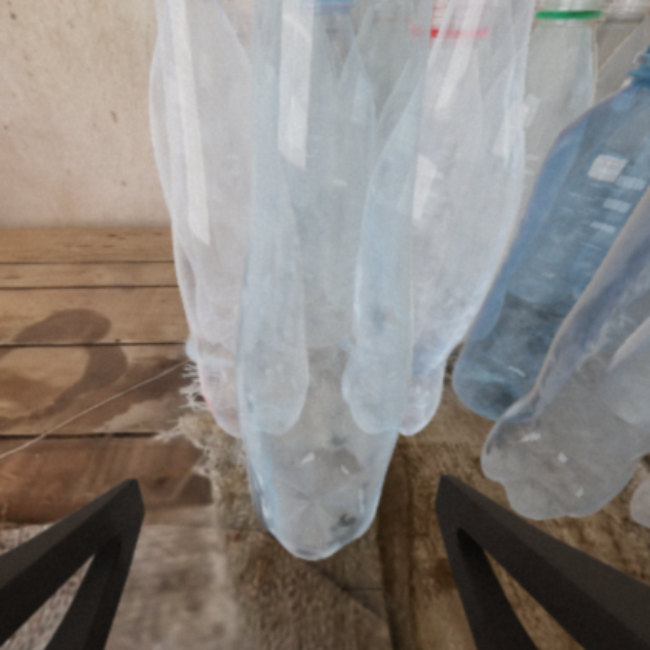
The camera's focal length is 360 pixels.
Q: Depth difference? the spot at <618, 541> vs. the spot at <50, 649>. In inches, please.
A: 4.9 inches.
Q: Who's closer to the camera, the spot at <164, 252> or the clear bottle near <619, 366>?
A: The clear bottle near <619, 366>.
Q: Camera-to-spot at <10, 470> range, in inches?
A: 7.8 inches.
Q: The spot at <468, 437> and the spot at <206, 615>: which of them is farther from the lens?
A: The spot at <468, 437>.
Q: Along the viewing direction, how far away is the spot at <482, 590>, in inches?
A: 3.3 inches.
